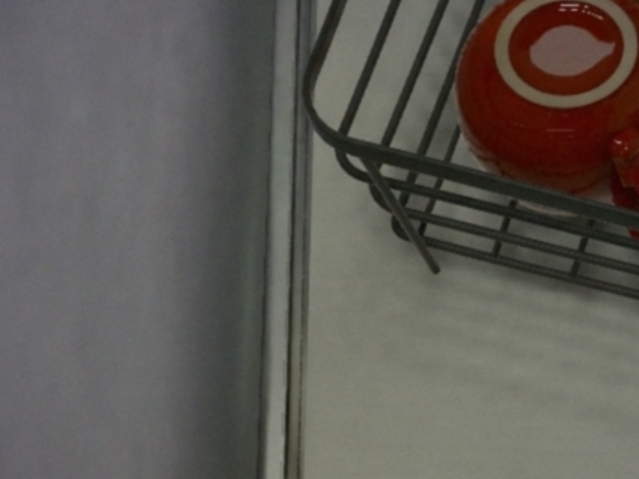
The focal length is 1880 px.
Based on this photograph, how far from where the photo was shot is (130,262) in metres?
0.639

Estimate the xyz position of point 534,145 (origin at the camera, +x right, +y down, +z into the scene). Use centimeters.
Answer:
(7.6, -3.3, 66.2)

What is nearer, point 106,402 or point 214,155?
point 106,402

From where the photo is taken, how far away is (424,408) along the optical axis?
2.314ft

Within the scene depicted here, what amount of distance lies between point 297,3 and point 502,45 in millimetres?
173

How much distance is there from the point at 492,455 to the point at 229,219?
0.181 metres

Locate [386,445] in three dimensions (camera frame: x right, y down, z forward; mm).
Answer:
(25, 76, 701)

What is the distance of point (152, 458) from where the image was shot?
2.164 feet

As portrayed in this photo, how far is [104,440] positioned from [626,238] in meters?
0.186

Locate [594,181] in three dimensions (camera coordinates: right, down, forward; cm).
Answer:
(9.8, -2.1, 67.0)

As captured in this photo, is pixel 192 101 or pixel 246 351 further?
pixel 246 351

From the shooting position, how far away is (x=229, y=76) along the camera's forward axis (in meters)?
0.825

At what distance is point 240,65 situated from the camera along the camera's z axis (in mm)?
851

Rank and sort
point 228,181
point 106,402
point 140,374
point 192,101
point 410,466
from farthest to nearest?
point 228,181
point 192,101
point 410,466
point 140,374
point 106,402

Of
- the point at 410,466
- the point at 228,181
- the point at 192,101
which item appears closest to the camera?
the point at 410,466

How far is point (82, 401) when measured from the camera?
1.887 feet

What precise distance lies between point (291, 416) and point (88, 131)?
0.616 feet

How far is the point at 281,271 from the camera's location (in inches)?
29.87

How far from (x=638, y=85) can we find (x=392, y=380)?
0.481ft

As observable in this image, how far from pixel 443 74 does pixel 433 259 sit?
9.4 centimetres

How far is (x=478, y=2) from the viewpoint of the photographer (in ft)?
2.485

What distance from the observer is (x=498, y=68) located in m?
0.668

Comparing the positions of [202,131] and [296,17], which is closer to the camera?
[202,131]
